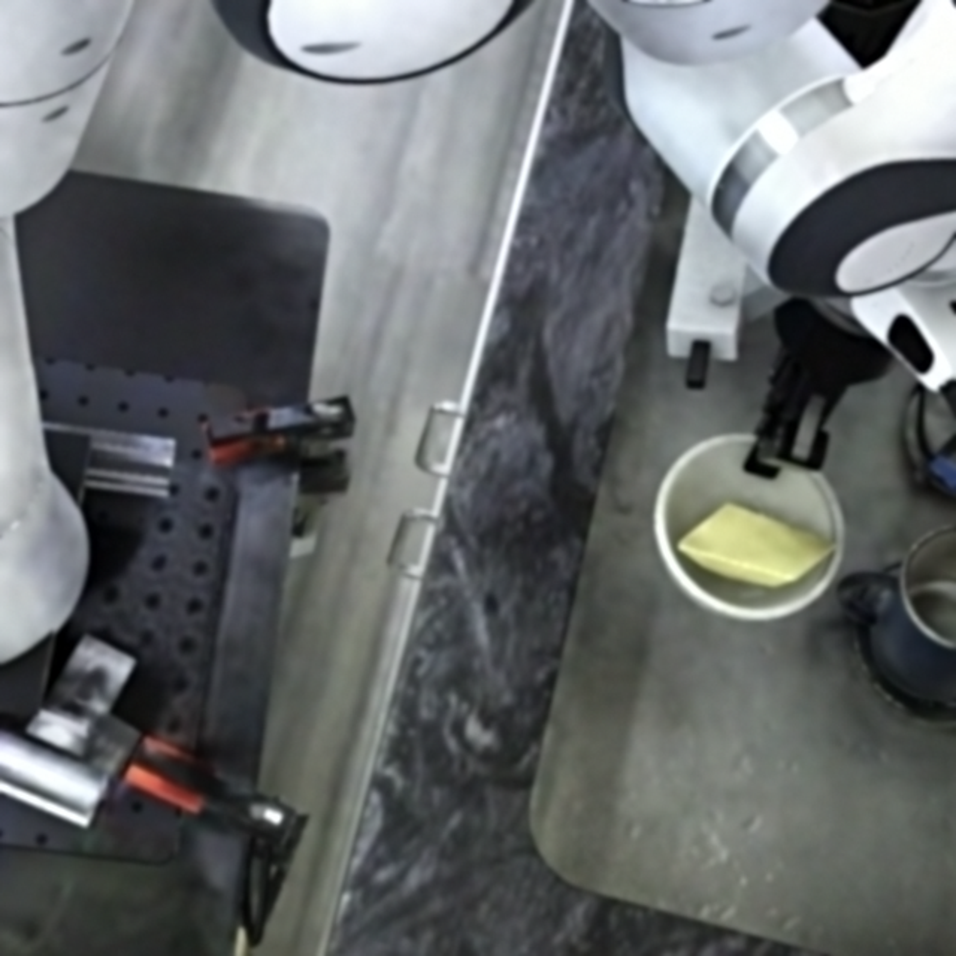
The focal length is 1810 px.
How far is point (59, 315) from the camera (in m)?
1.168
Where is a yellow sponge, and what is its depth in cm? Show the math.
Pixel: (740, 544)
Endpoints: (697, 528), (807, 569)
Size in pixels = √((807 − 697)² + (569 − 528)²) = 117 px
Real size ≈ 6.8 cm
Depth = focal length × real size / size in pixels = 1810 × 6.8 / 117 = 105.2 cm
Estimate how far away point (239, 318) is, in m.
1.188
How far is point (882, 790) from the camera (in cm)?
118.7
